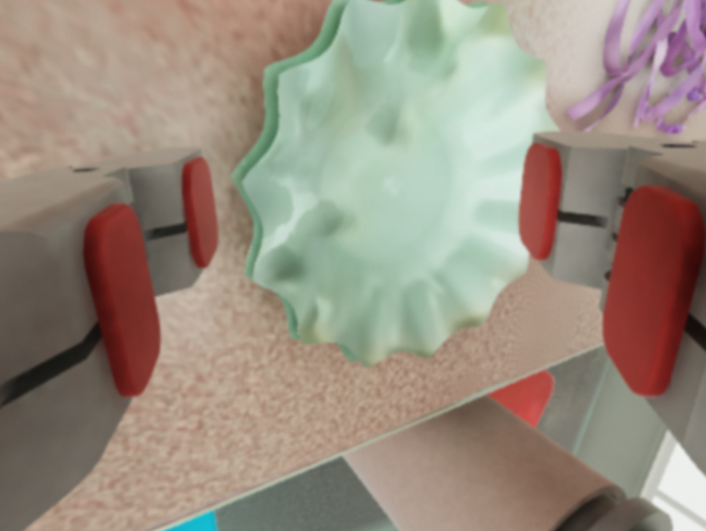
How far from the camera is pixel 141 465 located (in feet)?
0.733

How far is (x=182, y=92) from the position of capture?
18.0cm

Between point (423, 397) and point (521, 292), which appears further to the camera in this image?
point (521, 292)

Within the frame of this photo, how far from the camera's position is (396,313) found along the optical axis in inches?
9.99

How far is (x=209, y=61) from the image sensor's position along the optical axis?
0.596ft

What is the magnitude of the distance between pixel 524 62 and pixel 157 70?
183mm

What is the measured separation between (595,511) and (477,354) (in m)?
0.129

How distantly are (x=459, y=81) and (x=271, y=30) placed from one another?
0.104 m

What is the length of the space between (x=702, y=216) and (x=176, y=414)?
23.5cm

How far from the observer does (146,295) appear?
0.077 m

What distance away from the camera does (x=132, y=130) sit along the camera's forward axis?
17.4 cm

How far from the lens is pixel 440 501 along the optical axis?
0.351 m

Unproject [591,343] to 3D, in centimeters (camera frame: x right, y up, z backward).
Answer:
(23.9, -7.8, -45.4)

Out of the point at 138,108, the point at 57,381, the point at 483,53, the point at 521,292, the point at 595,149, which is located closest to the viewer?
the point at 57,381

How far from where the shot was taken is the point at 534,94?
241 mm

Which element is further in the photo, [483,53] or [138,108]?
[483,53]

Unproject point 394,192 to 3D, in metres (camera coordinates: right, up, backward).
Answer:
(0.023, 0.043, -0.250)
